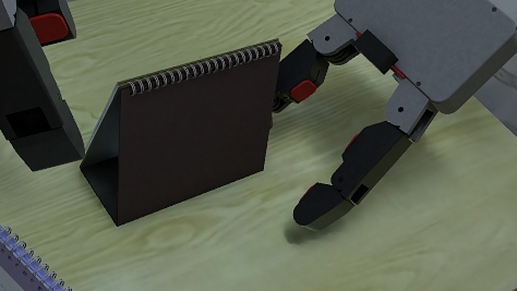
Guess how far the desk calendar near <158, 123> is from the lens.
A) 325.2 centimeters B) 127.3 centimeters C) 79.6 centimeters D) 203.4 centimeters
C
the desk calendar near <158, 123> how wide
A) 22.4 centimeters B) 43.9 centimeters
A
